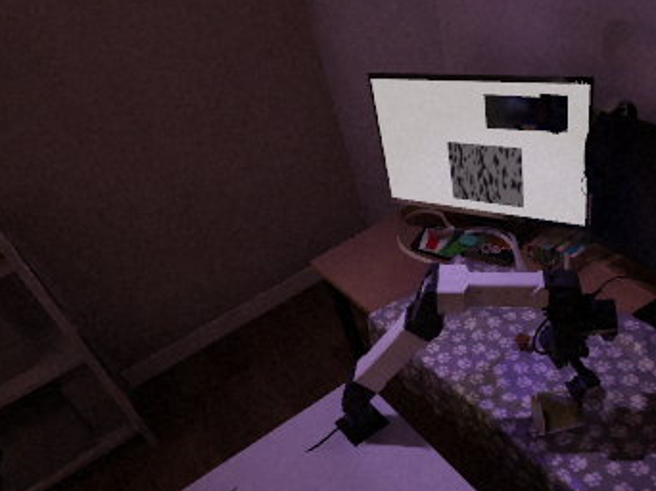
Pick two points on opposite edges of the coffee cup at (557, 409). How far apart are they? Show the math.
Physical span ≈ 7.9 cm
Edges: (553, 391), (562, 429)
Span in the image = √((562 − 553)² + (429 − 391)²) = 39 px
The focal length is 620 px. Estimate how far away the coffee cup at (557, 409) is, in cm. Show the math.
Depth = focal length × physical span ÷ span in the image = 620 × 7.9 ÷ 39 = 125.6 cm
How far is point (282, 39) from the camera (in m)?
2.51
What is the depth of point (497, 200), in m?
1.68
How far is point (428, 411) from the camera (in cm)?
238.2
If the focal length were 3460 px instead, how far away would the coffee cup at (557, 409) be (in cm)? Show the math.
Depth = focal length × physical span ÷ span in the image = 3460 × 7.9 ÷ 39 = 700.9 cm
